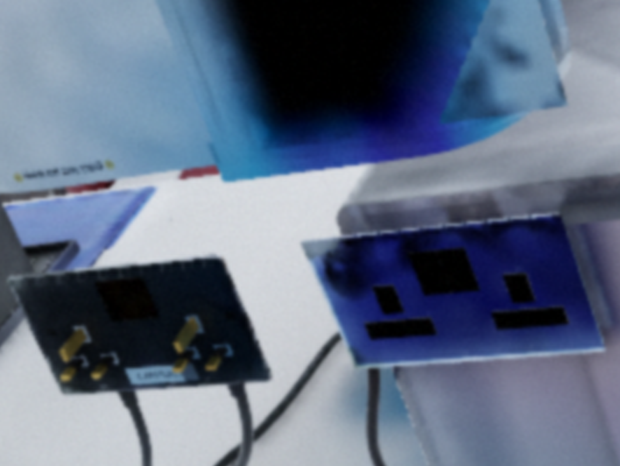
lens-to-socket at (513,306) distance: 82.9 centimeters
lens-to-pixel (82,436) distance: 125.3 centimeters
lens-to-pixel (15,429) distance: 129.7 centimeters
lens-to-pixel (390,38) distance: 76.4 centimeters
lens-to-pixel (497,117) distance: 77.9 centimeters
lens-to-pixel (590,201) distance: 81.1 centimeters
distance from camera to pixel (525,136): 86.1 centimeters
